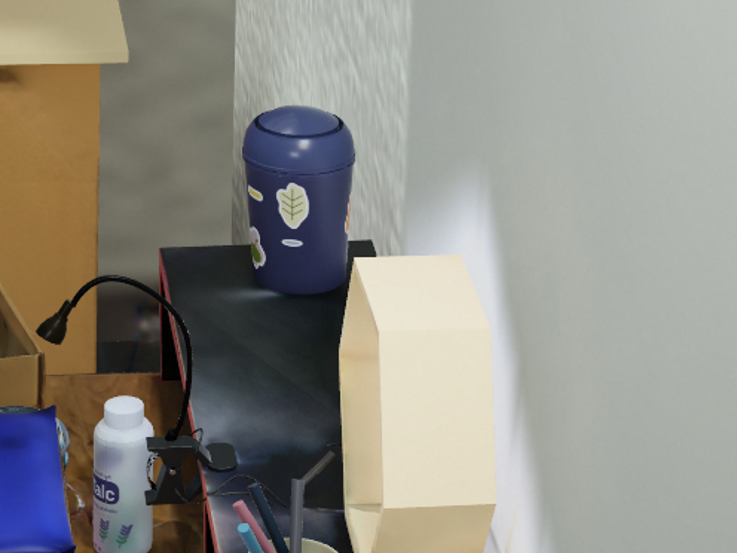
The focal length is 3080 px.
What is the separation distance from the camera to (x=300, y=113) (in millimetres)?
3391

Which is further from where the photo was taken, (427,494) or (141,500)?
(141,500)

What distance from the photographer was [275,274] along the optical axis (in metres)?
3.43

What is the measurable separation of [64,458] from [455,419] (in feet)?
2.28

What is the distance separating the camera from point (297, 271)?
3.42 m

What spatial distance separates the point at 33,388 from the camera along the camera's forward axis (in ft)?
11.14

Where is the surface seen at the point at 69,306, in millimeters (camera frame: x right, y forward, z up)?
(-289, 2974, -29)

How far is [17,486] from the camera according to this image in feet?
9.83

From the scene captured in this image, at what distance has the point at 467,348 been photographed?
2.72 metres

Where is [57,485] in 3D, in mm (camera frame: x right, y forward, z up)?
(-305, 3022, -205)

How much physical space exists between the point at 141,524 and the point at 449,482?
1.898 feet

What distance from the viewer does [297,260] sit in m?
3.41

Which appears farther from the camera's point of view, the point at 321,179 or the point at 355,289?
the point at 321,179

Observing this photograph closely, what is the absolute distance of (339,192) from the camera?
133.71 inches

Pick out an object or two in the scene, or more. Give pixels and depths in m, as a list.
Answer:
- hexagonal shelf (425,367): 2.711 m
- dark grey bent stick (297,504): 2.723 m

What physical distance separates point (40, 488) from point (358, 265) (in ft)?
1.35

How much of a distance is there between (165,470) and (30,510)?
6.34 inches

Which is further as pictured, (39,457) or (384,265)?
(39,457)
